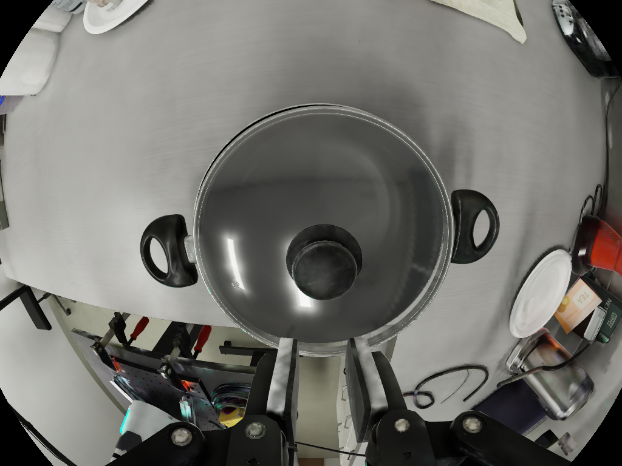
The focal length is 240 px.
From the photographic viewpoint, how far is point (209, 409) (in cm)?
40.3

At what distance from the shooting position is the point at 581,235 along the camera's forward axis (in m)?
0.292

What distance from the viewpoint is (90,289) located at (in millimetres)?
368

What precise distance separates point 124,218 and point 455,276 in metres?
0.562

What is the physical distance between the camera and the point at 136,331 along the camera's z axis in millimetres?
485

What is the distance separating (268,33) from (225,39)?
59 mm

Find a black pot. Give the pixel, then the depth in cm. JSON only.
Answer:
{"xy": [180, 252], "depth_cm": 21.5}

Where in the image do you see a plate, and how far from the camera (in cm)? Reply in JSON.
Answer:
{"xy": [537, 289], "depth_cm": 35.8}

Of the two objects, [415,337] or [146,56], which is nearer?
[146,56]

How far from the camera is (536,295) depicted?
0.363 meters

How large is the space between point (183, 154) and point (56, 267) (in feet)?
1.697

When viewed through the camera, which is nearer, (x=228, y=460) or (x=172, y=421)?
(x=228, y=460)

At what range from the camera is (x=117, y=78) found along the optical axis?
9.38 inches

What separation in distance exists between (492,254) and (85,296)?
0.862 m

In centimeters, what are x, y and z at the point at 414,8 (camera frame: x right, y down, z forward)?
(14.8, -32.1, 21.1)

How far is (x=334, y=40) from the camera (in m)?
0.237

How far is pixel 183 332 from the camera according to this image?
419 millimetres

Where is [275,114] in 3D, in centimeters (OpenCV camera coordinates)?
(-2.8, -9.4, 17.4)

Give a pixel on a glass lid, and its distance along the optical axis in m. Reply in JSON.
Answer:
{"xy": [345, 227], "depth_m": 0.178}

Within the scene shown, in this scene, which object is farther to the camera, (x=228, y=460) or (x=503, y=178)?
(x=503, y=178)
